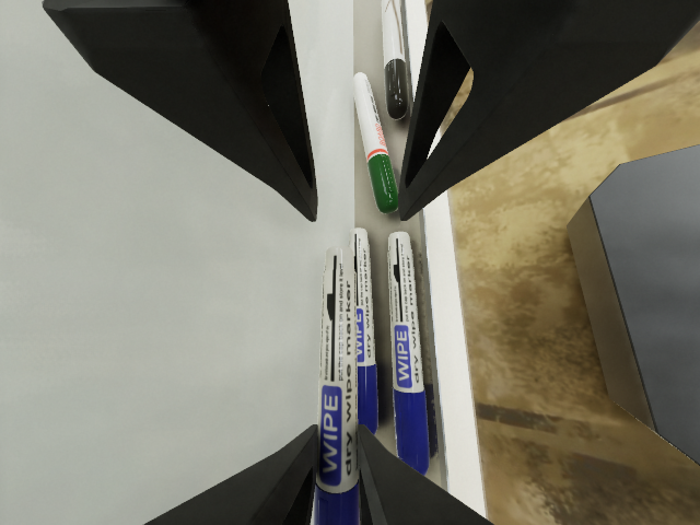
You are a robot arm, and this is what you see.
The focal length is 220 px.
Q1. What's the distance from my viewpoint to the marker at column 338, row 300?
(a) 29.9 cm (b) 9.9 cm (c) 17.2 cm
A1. b

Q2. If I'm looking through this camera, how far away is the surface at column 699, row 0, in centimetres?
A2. 2.6 cm

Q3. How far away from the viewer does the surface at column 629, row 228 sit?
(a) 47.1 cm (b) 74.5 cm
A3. a

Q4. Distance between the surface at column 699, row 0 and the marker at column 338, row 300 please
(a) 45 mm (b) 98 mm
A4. b

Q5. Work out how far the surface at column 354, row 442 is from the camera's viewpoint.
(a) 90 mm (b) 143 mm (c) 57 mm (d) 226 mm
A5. a

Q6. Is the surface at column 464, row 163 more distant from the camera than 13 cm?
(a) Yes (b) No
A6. b

